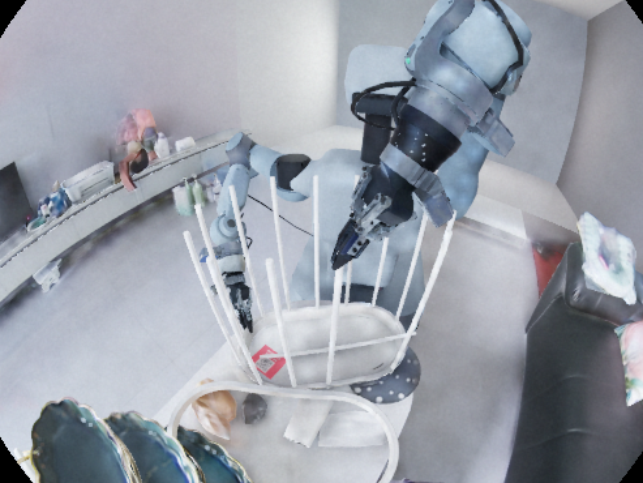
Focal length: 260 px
closer to camera: point (386, 62) or the white rod at pixel (341, 278)? The white rod at pixel (341, 278)
Give me the depth of point (459, 176). Measure in centimetres. 54 centimetres
is point (341, 462) nearer to camera compared to point (600, 231)
Reply YES or NO. YES
